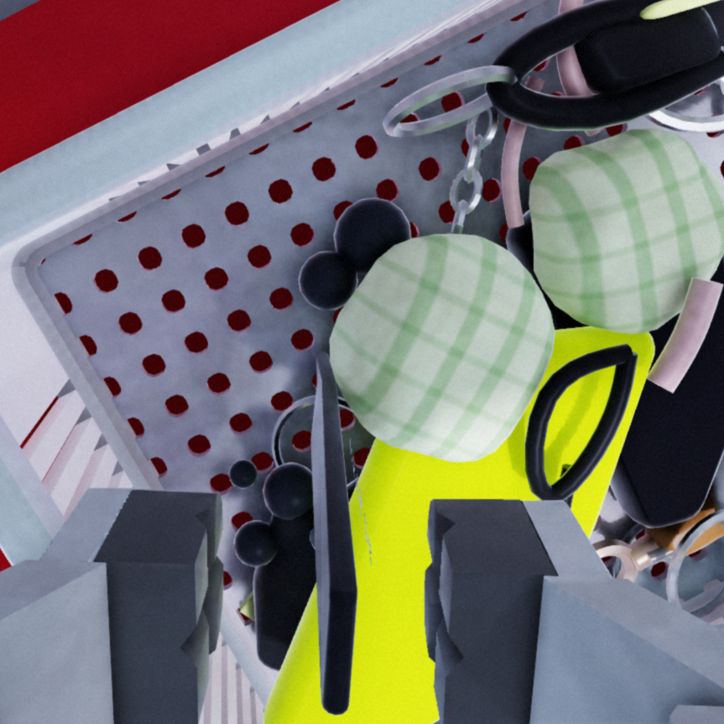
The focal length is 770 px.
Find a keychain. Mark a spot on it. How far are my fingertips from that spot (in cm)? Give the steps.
Where the fingertips would meet: at (324, 544), depth ≈ 9.1 cm
Keychain: at (632, 211), depth ≈ 11.7 cm
Forward = object depth - fingertip depth = 11.7 - 9.1 = 2.6 cm
Right of the fingertips ≈ 4.7 cm
Down from the fingertips ≈ -4.2 cm
Total distance = √(forward² + right² + down²) = √(2.6² + 4.7² + (-4.2)²) = 6.8 cm
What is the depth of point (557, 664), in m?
0.069
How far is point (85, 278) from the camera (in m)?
0.144
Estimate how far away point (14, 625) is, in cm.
6.2
